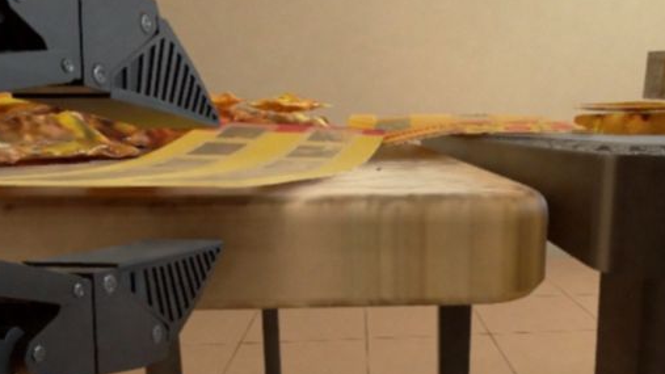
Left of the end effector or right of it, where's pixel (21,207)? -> Left
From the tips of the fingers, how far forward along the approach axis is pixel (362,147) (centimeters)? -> Roughly 24.6 cm
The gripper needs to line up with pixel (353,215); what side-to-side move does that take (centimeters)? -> Right 5.6 cm
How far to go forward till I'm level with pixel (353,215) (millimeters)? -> Roughly 24 mm
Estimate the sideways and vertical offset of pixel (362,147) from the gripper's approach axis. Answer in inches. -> Right 1.2 in, then up 1.2 in
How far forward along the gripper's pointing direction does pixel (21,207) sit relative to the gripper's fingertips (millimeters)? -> Roughly 10 mm
